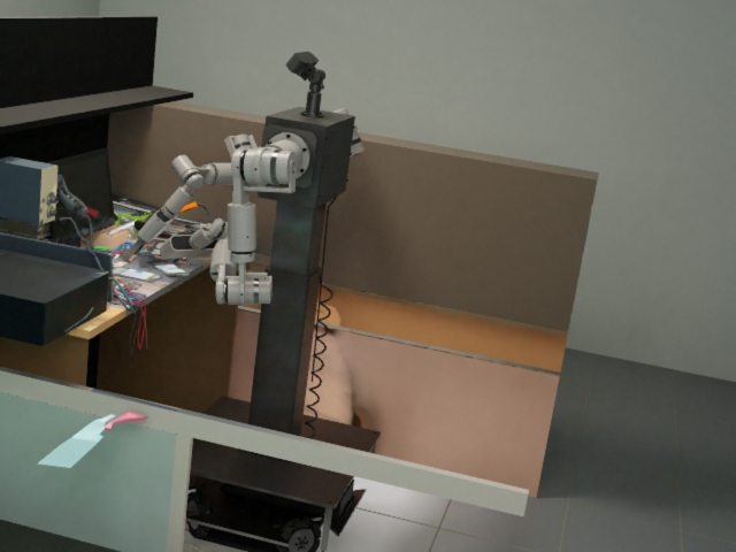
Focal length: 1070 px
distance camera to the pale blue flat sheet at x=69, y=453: 2.41 m
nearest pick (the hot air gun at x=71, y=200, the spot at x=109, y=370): the hot air gun at x=71, y=200
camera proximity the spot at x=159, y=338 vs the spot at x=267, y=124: the spot at x=267, y=124
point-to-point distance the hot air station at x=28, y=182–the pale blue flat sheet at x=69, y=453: 0.88 m
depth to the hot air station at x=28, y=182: 2.93 m
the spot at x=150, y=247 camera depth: 3.51 m
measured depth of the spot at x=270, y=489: 3.09 m
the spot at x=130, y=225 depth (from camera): 3.52 m
